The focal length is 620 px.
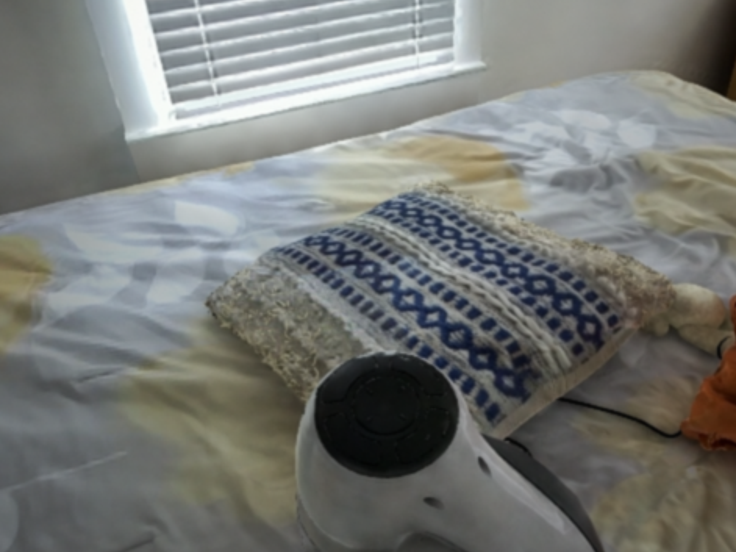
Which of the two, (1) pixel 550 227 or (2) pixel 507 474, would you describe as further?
(1) pixel 550 227

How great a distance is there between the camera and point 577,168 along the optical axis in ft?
4.00

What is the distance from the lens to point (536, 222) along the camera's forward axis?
110.3cm

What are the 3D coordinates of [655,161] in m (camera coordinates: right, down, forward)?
(0.555, -0.220, 1.194)

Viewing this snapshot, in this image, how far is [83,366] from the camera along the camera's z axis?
876mm

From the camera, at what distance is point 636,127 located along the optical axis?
1343mm

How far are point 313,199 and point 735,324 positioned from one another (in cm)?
78.2

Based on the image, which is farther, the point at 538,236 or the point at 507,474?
the point at 538,236

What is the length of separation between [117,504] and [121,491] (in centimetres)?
1.7

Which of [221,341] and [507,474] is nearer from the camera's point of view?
[507,474]

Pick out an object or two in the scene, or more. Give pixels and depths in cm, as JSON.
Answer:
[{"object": "throw pillow", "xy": [383, 290], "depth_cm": 80.1}]

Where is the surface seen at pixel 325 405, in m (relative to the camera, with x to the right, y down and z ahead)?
(-0.020, 0.062, 0.294)

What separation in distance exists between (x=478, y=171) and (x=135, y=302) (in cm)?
71.9

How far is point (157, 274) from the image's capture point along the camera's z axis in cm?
104.6

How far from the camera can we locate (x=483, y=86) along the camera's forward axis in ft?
6.61

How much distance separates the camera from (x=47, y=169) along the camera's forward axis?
5.347 ft

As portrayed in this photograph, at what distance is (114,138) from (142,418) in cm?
108.5

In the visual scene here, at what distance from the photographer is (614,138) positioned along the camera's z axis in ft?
4.27
